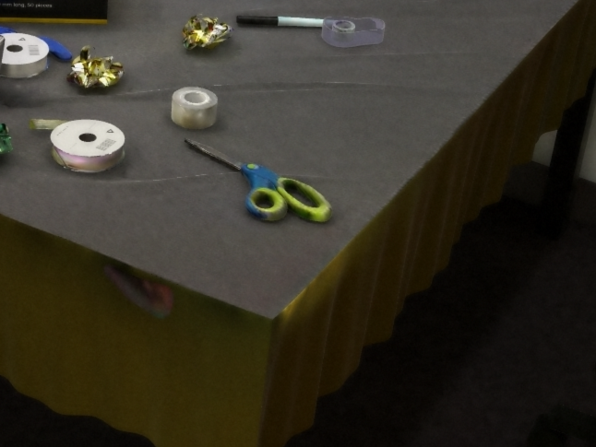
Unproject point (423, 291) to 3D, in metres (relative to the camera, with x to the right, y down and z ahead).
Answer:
(0.230, 0.125, 2.853)

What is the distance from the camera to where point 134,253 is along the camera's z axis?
1.610 meters

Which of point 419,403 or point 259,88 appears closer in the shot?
point 259,88

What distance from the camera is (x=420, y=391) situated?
2612mm

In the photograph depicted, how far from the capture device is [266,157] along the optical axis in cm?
179.6

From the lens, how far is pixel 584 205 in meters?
3.083

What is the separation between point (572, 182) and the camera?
2968 mm

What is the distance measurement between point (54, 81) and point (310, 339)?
47.6 cm

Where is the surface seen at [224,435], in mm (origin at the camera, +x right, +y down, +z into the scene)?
(-77, 224, 1651)

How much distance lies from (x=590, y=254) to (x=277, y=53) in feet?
3.904

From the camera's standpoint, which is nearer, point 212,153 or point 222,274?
point 222,274

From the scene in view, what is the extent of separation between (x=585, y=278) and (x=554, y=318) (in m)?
0.155

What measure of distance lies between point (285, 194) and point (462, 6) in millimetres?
601

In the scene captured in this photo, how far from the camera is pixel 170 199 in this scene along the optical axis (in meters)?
1.703

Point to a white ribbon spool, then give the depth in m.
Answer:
(92, 142), 1.744 m

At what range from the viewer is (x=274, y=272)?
160.7cm

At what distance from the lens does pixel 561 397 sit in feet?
8.642

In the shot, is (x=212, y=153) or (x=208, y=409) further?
(x=212, y=153)
